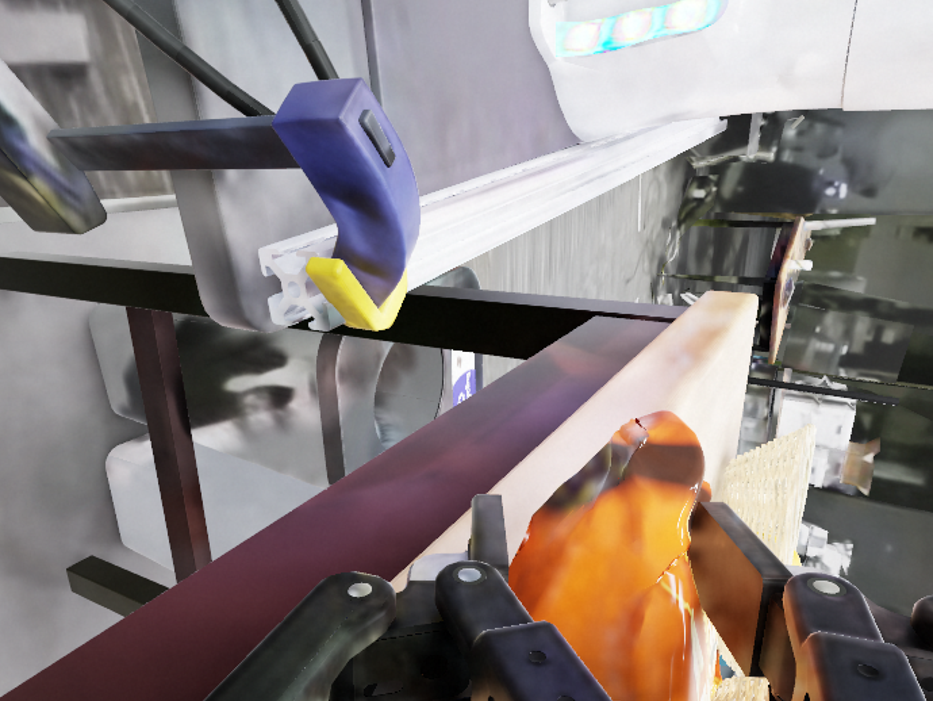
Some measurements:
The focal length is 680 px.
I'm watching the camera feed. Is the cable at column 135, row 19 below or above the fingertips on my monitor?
Above.

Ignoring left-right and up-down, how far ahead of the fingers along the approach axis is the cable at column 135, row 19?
0.035 meters.

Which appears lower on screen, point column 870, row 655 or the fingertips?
Point column 870, row 655.

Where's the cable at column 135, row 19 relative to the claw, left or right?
Left.

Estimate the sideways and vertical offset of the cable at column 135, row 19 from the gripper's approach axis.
Left by 0.115 meters and up by 0.120 meters.

